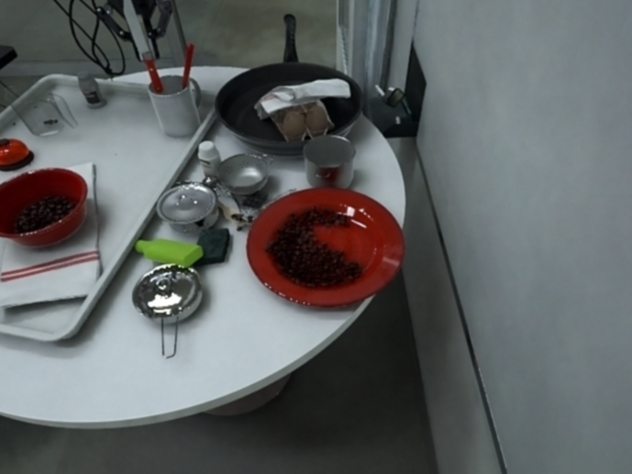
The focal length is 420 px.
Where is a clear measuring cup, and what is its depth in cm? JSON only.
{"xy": [38, 115], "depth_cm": 84.8}
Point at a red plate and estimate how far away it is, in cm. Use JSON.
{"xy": [371, 218], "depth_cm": 73.8}
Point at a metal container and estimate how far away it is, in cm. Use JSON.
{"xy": [337, 162], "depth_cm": 83.9}
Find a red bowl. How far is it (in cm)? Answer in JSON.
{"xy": [42, 183], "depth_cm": 74.5}
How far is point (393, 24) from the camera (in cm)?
146.5
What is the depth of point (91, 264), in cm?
67.4
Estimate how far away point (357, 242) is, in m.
0.721
